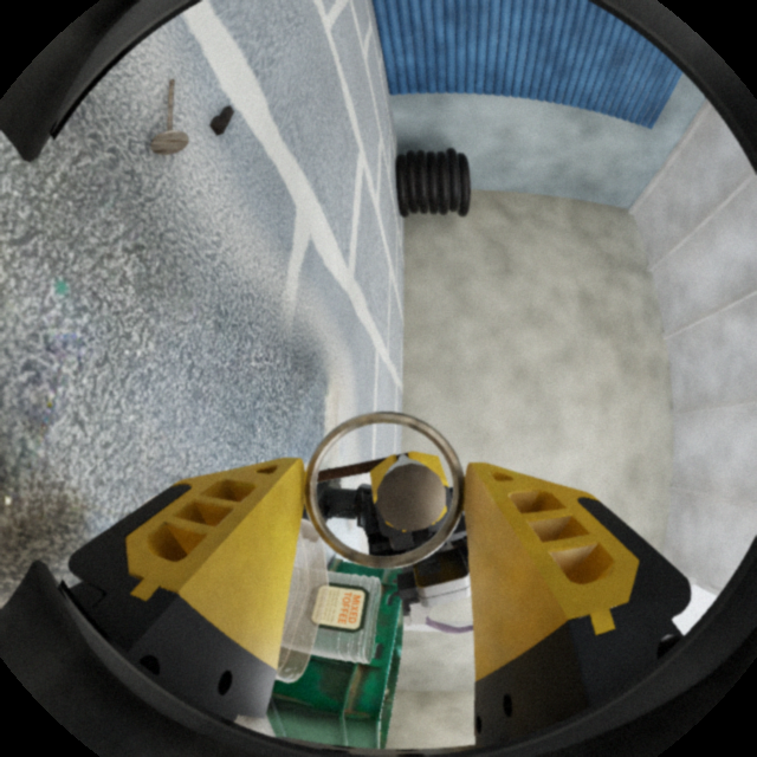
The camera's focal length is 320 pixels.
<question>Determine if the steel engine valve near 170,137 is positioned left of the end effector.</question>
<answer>yes</answer>
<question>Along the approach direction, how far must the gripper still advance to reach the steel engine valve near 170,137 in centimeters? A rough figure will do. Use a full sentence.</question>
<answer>The gripper's remaining advance to be level with the steel engine valve near 170,137 is 17cm.</answer>
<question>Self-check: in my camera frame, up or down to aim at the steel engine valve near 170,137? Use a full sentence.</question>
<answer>To line up on the steel engine valve near 170,137, the camera view shows the gripper should go up.</answer>
